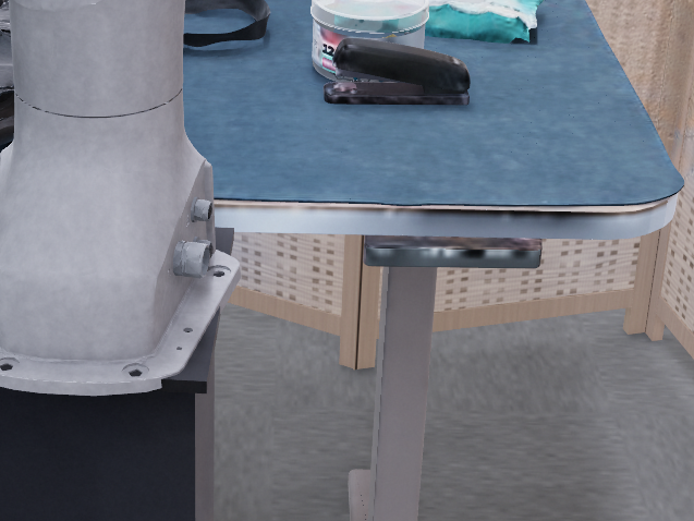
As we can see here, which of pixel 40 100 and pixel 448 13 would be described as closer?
pixel 40 100

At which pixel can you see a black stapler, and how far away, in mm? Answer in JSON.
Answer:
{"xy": [368, 58], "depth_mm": 1309}

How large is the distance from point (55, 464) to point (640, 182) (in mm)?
509

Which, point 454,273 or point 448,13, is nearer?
point 448,13

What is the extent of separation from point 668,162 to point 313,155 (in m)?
0.29

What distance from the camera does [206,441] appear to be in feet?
3.70

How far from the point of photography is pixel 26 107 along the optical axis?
3.109ft

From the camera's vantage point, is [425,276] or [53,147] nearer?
[53,147]

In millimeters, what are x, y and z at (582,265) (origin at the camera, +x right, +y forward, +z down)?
(366, 2367, 7)

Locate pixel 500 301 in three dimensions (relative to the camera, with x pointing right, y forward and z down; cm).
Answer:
(23.7, 235.3, 6.3)

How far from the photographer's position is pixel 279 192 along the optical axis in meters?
1.17

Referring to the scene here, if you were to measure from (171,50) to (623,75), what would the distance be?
59.8 cm

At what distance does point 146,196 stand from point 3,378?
0.468 ft

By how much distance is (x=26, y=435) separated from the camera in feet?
3.38

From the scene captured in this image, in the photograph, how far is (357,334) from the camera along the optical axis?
2.30 meters

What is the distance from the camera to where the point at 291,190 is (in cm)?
117.3

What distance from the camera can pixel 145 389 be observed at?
0.92 metres

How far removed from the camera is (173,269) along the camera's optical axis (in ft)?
3.15
